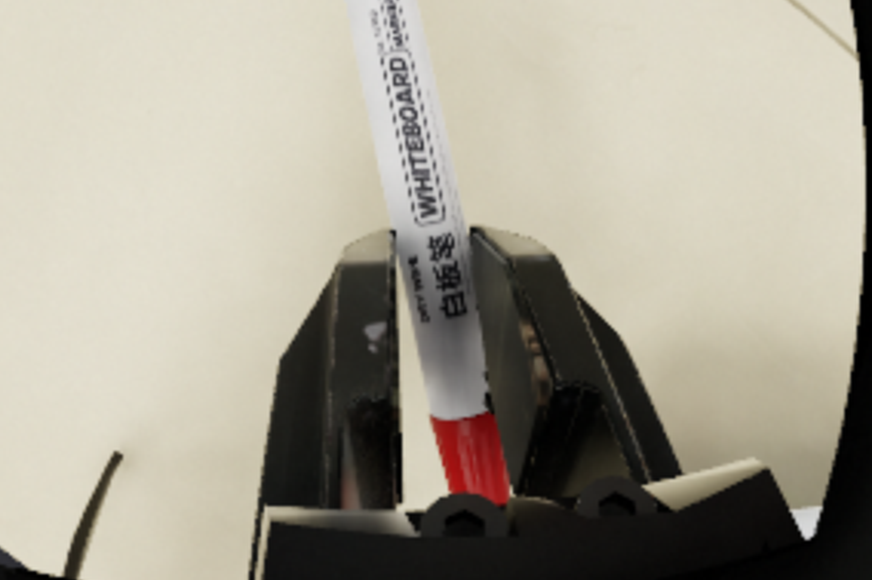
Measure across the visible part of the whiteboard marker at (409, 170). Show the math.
Actual size ≈ 1.4 cm
Edge pixels: (381, 177), (453, 162)
Size in the image = √((453 − 381)² + (177 − 162)²) = 74 px
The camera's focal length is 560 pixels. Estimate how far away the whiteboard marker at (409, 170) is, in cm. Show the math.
Depth = focal length × actual size / size in the image = 560 × 1.4 / 74 = 10.6 cm
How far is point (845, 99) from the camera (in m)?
0.18
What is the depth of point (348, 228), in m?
0.19
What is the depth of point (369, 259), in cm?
8.1
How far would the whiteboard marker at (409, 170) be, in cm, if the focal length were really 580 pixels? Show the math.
Depth = focal length × actual size / size in the image = 580 × 1.4 / 74 = 11.0 cm
